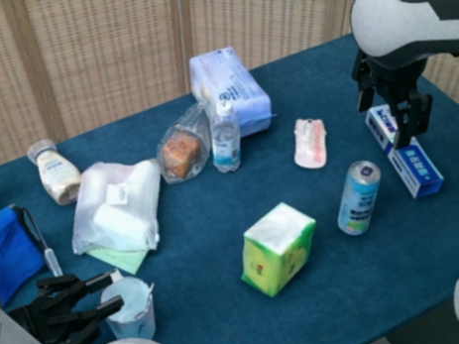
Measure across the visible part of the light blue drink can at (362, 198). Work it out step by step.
Real size ≈ 5.5 cm
Endpoints: (343, 194), (374, 201)
Size in the image = √((374 - 343)² + (201 - 194)²) = 32 px
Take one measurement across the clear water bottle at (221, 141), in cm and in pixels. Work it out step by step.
Real size ≈ 5.4 cm
Endpoints: (212, 141), (239, 141)
Size in the image = 239 - 212 = 27 px
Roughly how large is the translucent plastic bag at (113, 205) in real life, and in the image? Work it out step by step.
Real size ≈ 15.0 cm
Endpoints: (76, 205), (156, 207)
Size in the image = √((156 - 76)² + (207 - 205)²) = 80 px
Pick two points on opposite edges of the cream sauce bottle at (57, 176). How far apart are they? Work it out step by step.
Real size ≈ 7.5 cm
Endpoints: (45, 189), (71, 163)
Size in the image = √((71 - 45)² + (189 - 163)²) = 37 px
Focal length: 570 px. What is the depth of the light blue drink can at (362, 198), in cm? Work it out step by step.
Distance from the camera = focal length × real size / size in the image = 570 × 5.5 / 32 = 98.0 cm
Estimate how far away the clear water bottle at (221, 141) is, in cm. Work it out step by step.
Distance from the camera = focal length × real size / size in the image = 570 × 5.4 / 27 = 114.0 cm
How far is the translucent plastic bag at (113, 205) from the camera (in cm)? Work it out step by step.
Distance from the camera = focal length × real size / size in the image = 570 × 15.0 / 80 = 106.9 cm
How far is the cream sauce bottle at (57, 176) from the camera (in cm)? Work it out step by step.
Distance from the camera = focal length × real size / size in the image = 570 × 7.5 / 37 = 115.5 cm
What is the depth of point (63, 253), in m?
1.065
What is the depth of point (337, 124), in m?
1.248
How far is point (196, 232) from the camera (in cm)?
107.8
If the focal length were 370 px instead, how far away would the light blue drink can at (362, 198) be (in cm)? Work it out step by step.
Distance from the camera = focal length × real size / size in the image = 370 × 5.5 / 32 = 63.6 cm
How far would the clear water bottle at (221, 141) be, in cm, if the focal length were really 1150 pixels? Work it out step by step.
Distance from the camera = focal length × real size / size in the image = 1150 × 5.4 / 27 = 230.0 cm
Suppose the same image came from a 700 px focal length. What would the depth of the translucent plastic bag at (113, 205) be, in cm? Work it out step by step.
Distance from the camera = focal length × real size / size in the image = 700 × 15.0 / 80 = 131.2 cm
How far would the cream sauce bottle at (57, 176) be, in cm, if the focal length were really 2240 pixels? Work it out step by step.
Distance from the camera = focal length × real size / size in the image = 2240 × 7.5 / 37 = 454.1 cm
